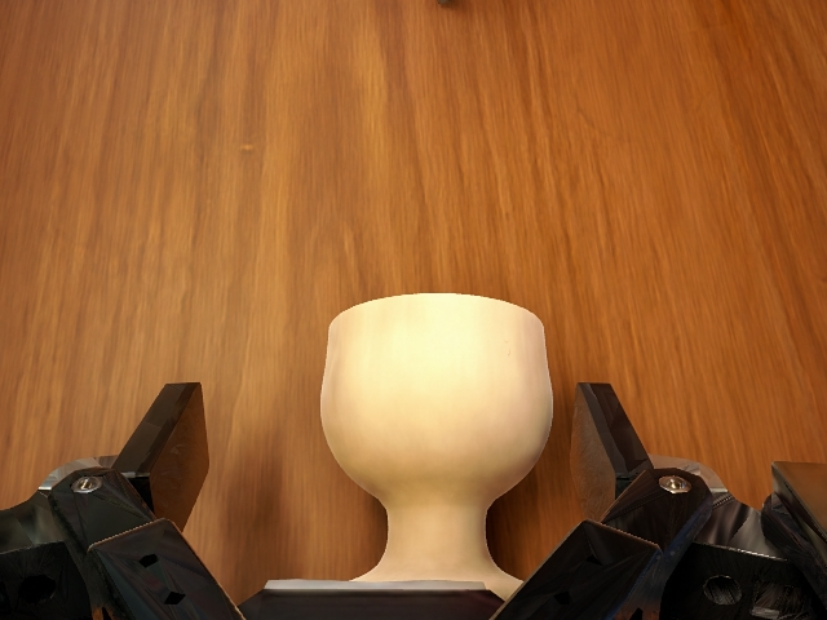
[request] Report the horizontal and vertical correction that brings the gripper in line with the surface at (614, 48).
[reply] 6.5 centimeters right, then 7.0 centimeters up
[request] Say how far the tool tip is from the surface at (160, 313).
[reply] 6.8 centimeters
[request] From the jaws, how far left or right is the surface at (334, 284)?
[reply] 1.5 centimeters left
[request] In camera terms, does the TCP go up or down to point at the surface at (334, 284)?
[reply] up
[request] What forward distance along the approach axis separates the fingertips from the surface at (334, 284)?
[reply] 3.7 centimeters
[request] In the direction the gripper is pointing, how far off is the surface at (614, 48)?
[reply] 9.1 centimeters
